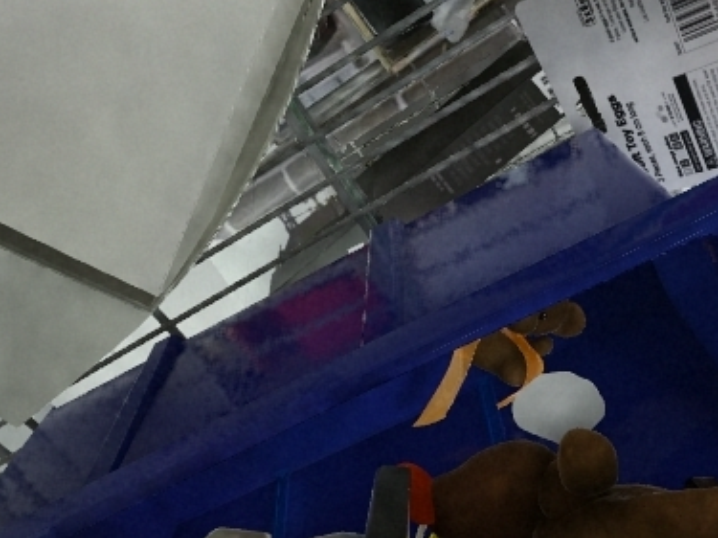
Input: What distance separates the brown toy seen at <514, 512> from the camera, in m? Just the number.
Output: 0.150
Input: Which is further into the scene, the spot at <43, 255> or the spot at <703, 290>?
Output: spot at <703, 290>
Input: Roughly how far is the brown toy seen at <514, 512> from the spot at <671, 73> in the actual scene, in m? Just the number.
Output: 0.209
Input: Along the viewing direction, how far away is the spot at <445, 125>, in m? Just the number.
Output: 0.863
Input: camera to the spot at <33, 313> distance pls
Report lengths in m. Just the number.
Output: 0.205
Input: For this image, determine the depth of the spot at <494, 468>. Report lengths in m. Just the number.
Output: 0.153
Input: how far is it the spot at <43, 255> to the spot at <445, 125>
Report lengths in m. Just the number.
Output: 0.701
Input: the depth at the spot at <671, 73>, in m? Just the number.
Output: 0.289
